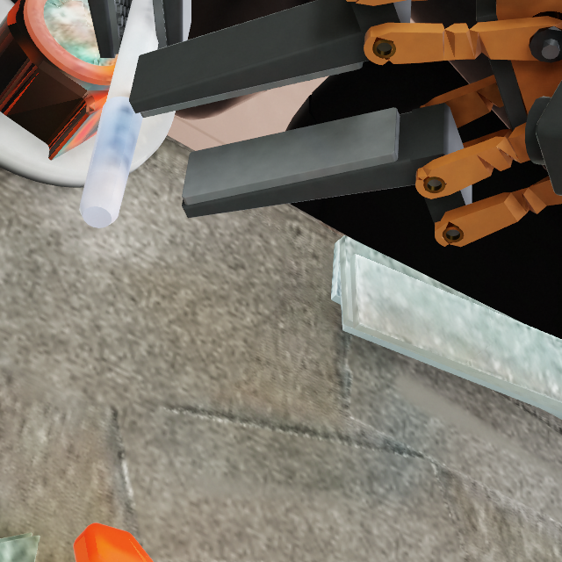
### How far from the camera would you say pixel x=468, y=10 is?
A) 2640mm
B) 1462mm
B

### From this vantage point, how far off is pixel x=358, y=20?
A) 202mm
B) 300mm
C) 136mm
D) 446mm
D

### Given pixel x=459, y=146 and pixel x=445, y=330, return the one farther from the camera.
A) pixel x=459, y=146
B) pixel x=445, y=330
B

